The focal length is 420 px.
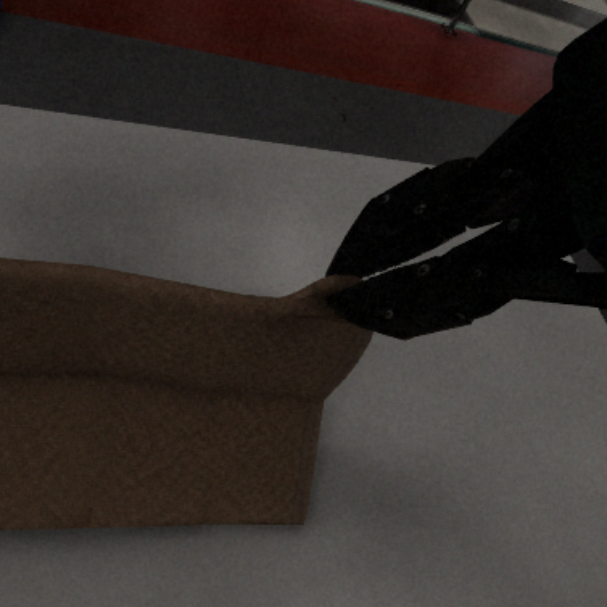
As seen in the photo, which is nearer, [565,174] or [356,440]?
[565,174]

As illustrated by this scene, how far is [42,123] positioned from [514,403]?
1.889ft

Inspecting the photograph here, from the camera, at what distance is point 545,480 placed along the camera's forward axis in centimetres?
42.9

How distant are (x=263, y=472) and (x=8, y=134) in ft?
1.315

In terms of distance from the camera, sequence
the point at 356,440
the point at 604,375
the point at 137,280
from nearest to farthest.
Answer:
the point at 137,280 < the point at 356,440 < the point at 604,375

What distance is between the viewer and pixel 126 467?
0.267 meters

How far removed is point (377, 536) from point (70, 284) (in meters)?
0.303

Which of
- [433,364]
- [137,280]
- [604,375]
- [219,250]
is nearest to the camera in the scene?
[137,280]

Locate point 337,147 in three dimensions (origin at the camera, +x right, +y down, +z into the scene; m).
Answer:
(0.139, -0.681, 1.944)

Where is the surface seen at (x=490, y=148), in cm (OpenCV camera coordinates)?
(7.6, -6.3, 18.7)

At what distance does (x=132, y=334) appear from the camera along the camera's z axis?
0.771 feet

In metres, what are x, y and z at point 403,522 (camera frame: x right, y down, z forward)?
(0.085, 0.190, 0.351)

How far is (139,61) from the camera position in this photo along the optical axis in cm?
177.0

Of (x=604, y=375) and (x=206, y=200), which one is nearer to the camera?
(x=206, y=200)

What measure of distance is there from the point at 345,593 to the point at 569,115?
0.328 metres

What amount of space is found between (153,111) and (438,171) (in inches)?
68.03

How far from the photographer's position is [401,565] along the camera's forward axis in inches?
13.05

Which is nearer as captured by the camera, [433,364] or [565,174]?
[565,174]

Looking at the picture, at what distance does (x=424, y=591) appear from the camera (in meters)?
0.328

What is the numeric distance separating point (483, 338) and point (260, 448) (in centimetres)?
31.5

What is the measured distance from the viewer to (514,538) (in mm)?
383

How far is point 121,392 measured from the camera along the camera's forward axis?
0.898ft

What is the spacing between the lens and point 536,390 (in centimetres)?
48.8
